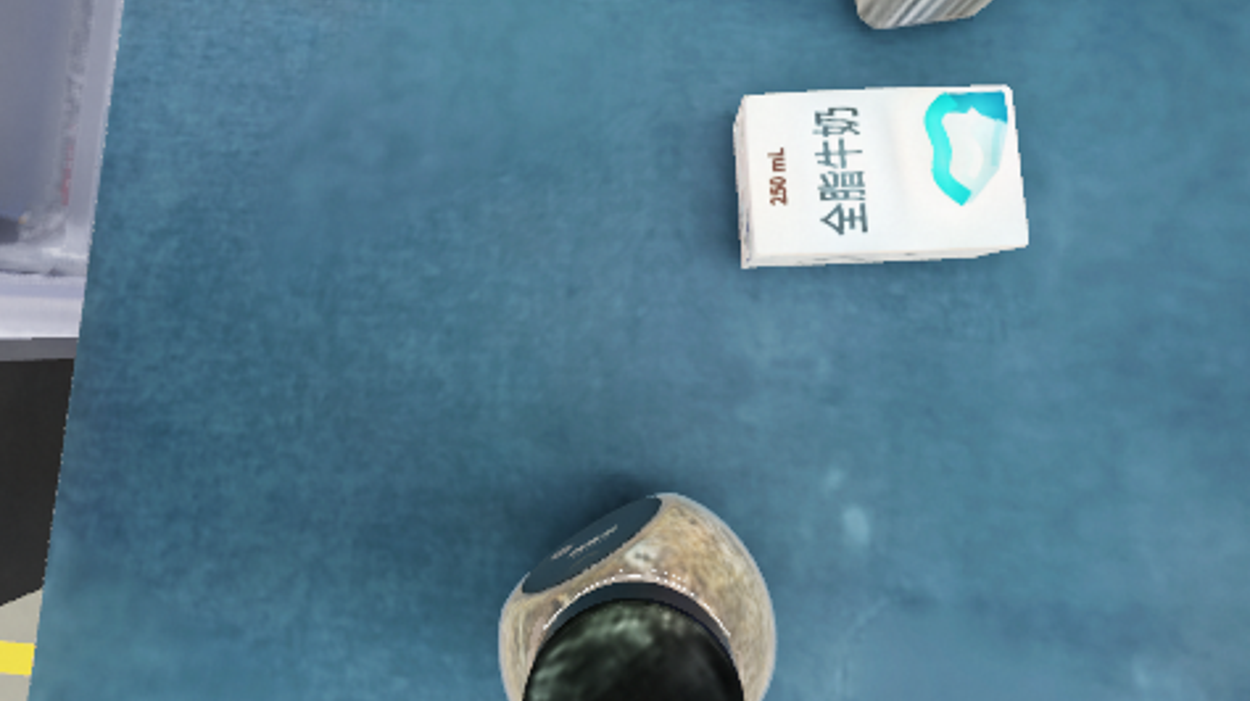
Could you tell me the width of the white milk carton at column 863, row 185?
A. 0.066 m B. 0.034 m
A.
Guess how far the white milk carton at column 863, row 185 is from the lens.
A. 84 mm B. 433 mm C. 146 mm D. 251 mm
D.
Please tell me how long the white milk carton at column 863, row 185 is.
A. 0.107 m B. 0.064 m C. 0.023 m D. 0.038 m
A.
